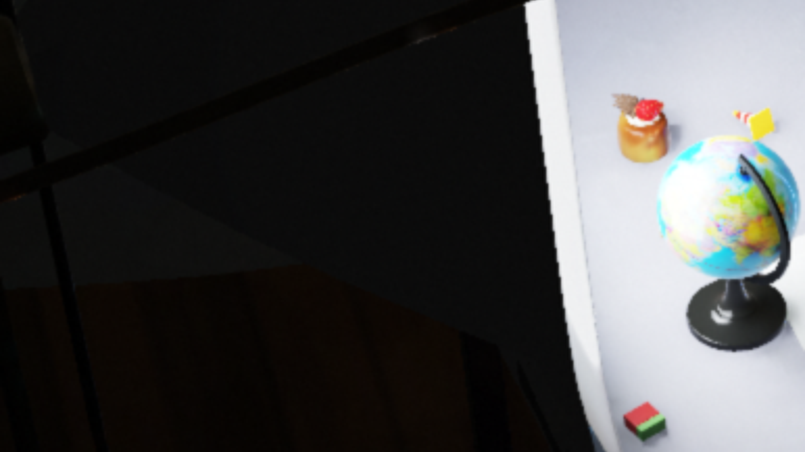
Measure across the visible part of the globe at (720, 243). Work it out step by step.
Physical size ≈ 12.4 cm
Opposite edges: (665, 243), (791, 243)
Size in pixels = 791 - 665 = 126 px
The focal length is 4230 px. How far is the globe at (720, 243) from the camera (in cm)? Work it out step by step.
Depth = focal length · physical size / size in pixels = 4230 · 12.4 / 126 = 416.3 cm
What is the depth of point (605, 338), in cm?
416.4
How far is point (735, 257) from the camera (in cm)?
402.6
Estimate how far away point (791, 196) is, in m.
4.041
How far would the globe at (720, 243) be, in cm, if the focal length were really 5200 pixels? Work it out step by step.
Depth = focal length · physical size / size in pixels = 5200 · 12.4 / 126 = 511.7 cm
